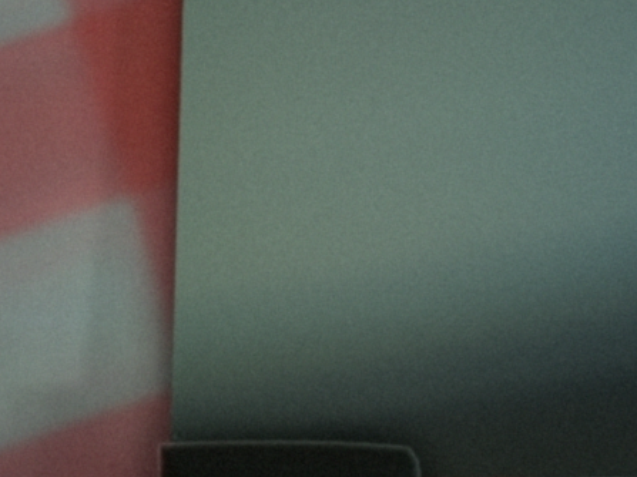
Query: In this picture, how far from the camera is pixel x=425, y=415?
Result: Roughly 148mm
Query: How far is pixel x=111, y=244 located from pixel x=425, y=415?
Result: Roughly 48mm
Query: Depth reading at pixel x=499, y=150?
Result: Roughly 157mm
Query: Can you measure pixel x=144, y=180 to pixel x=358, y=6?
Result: Roughly 36mm
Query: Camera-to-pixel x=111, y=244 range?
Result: Roughly 162mm
